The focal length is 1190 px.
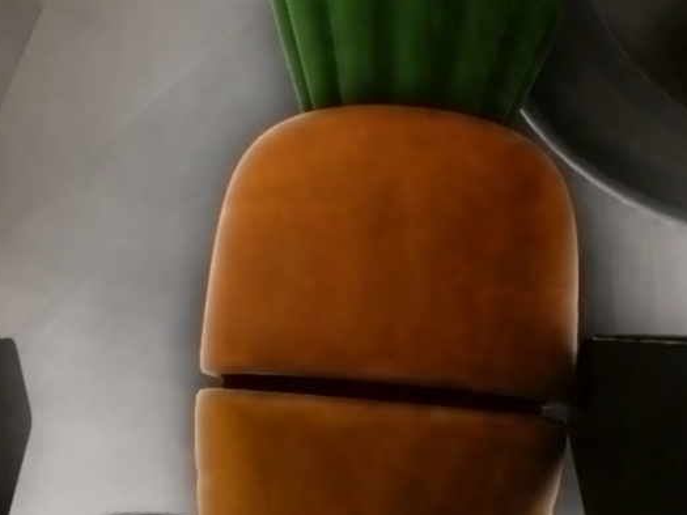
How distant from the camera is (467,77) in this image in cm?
11.3

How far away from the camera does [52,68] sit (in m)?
0.160

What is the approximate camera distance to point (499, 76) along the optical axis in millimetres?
116

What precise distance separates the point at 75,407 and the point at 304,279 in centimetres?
5.7

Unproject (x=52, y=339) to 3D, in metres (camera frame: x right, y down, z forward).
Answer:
(-0.037, 0.010, 0.152)

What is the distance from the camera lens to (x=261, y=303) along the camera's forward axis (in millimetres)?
106

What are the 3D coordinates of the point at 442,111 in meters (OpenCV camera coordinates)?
(0.009, -0.013, 0.110)

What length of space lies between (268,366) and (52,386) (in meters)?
0.056

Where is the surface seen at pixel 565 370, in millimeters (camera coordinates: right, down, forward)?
(21, 11, 111)

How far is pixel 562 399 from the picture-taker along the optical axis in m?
0.111

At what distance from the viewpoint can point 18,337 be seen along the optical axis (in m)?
0.153

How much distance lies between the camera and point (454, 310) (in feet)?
0.336

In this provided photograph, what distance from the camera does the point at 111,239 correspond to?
0.152m

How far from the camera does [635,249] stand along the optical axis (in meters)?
0.135
